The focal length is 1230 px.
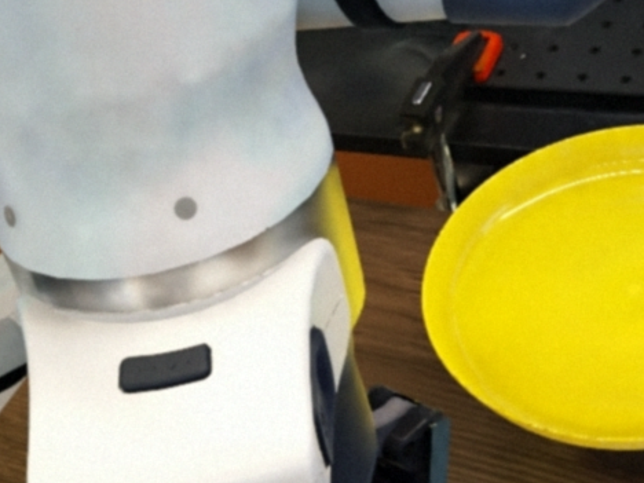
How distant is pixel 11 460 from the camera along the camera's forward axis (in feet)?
2.190

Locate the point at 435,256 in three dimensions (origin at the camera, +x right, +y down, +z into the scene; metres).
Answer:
(0.052, 0.007, 0.557)

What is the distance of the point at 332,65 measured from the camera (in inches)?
31.21

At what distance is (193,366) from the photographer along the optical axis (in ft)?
0.899

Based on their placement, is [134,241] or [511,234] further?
[511,234]

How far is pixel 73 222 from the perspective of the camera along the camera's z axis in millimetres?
278

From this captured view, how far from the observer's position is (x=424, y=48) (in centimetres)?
77.7

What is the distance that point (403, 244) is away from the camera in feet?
2.298

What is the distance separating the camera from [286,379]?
0.270m

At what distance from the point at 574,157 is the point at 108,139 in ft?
1.199

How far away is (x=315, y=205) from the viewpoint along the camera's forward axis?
298mm

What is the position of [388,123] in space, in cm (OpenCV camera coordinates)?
(4.0, -7.1, 73.3)

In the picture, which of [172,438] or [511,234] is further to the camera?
[511,234]

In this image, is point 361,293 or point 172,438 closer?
point 172,438

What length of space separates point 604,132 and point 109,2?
0.381 metres

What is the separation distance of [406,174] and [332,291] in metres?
1.314

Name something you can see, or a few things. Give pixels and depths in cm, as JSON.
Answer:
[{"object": "yellow plate", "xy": [595, 235], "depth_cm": 55.8}]

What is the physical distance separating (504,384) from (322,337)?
242 millimetres
